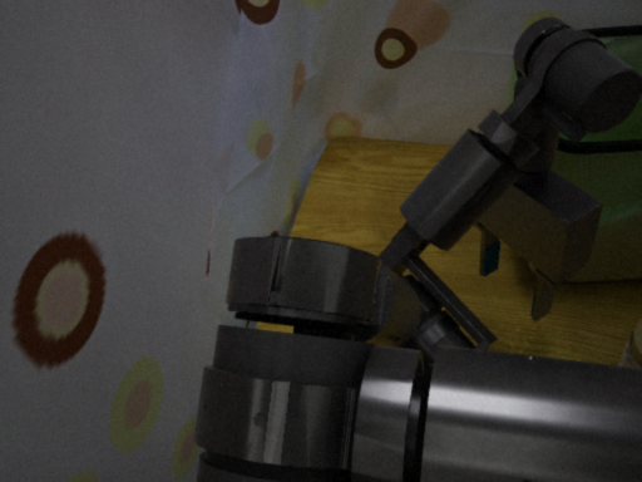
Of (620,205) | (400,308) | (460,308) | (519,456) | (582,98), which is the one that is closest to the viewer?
(519,456)

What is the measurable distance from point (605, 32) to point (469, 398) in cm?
72.2

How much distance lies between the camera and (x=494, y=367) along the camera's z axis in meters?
0.28

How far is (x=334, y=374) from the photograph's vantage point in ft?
0.95

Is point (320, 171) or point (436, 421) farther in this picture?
point (320, 171)

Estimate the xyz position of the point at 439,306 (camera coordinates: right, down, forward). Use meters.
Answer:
(0.109, 0.060, 0.604)

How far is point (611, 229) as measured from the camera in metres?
0.82

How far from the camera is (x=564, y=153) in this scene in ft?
2.37

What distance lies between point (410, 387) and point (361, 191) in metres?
0.83

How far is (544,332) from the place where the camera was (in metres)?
0.87

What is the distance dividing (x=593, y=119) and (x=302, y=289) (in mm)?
314

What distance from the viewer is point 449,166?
1.806 ft

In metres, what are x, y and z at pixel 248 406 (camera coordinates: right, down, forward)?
(-0.031, 0.070, 0.281)

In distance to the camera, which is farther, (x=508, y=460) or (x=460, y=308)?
(x=460, y=308)

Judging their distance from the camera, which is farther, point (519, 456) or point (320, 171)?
point (320, 171)

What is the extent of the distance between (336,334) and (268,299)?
8.4 centimetres

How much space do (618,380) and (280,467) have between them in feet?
0.48

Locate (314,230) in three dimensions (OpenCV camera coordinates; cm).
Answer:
(-1.1, -1.7, 104.9)

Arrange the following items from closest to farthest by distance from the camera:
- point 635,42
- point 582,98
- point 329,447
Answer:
point 329,447, point 582,98, point 635,42

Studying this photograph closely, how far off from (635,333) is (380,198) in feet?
1.50

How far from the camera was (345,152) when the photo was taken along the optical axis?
1.16m

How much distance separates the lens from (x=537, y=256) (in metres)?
0.66

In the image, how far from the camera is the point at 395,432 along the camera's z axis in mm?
271
